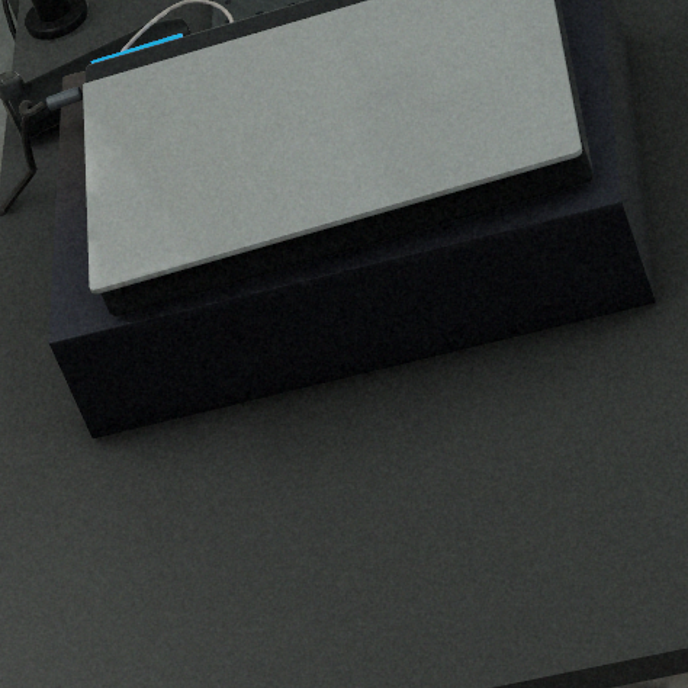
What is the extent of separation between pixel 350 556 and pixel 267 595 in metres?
0.06

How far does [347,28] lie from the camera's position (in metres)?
3.03

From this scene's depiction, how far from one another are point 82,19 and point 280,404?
0.52 metres

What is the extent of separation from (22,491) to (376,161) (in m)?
0.34

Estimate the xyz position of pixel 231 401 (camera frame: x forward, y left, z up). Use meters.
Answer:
(2.980, 0.077, -0.039)

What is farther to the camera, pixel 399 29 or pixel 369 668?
pixel 399 29

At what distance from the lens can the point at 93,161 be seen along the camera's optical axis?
300.3cm

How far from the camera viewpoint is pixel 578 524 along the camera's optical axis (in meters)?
2.80

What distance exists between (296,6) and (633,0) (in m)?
0.27

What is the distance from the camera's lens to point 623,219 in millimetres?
2883

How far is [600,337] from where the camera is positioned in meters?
2.92

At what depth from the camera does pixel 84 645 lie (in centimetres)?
284.9

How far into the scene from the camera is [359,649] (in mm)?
2770

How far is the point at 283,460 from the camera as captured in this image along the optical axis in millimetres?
2926

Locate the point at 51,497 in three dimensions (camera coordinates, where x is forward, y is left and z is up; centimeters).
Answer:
(297.0, 19.9, -10.4)

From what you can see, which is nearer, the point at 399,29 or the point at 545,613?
the point at 545,613
